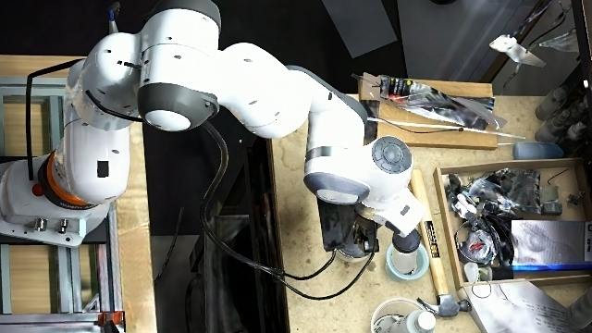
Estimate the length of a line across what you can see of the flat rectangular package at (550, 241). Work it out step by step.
True size ≈ 9.7 cm
Edge pixels: (550, 220), (550, 271)
Size in pixels = 271 - 220 = 51 px
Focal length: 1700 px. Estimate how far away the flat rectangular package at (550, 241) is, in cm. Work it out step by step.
Depth = focal length · true size / size in pixels = 1700 · 9.7 / 51 = 323.3 cm
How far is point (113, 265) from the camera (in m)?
3.139
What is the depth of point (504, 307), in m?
3.164
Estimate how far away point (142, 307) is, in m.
3.165
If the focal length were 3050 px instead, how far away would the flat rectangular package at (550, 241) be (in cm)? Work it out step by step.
Depth = focal length · true size / size in pixels = 3050 · 9.7 / 51 = 580.1 cm
